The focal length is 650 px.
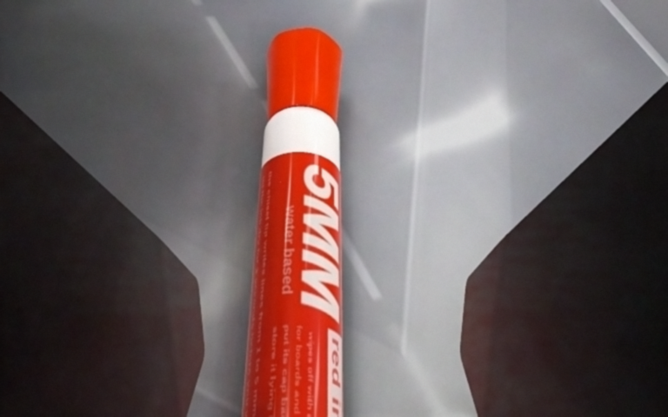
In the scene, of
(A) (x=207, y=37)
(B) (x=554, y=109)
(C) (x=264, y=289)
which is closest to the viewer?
(C) (x=264, y=289)

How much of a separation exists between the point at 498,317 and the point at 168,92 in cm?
11.1

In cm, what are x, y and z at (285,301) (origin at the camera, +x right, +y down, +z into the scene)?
(-0.8, 1.6, 11.5)

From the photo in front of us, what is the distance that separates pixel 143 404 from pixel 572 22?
0.200 m

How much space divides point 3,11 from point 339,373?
0.115 metres

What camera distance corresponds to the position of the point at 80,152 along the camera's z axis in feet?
0.449

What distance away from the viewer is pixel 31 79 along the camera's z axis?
0.144 meters

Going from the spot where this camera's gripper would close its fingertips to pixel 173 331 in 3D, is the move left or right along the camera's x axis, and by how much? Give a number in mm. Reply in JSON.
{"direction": "left", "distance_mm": 17}

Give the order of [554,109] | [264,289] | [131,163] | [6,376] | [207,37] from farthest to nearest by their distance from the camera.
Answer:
[554,109]
[207,37]
[131,163]
[264,289]
[6,376]

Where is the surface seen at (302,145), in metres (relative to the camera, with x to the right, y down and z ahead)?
(-0.007, -0.013, 0.135)

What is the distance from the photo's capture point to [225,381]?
0.395ft

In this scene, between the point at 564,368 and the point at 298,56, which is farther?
the point at 298,56

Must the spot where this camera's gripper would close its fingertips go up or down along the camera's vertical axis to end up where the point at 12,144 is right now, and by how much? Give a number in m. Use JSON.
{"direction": "up", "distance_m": 0.017}

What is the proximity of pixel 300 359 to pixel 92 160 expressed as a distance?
0.209 feet

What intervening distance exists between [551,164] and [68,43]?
0.419 ft

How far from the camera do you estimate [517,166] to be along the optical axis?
17.5 cm

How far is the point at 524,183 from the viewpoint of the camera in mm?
172

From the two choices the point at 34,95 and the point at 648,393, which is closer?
the point at 648,393

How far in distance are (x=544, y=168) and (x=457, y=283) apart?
0.049 metres

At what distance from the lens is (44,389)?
42 millimetres

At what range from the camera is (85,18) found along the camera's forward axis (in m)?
0.160

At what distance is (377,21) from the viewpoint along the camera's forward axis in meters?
0.193

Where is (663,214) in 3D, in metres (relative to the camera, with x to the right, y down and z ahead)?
(0.018, 0.000, 0.036)

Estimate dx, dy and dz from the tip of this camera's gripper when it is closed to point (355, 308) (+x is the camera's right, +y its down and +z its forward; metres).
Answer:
(0.005, 0.008, 0.054)

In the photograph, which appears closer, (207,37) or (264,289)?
(264,289)

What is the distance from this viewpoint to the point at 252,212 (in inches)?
5.63

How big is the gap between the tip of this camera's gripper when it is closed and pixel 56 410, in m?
0.045
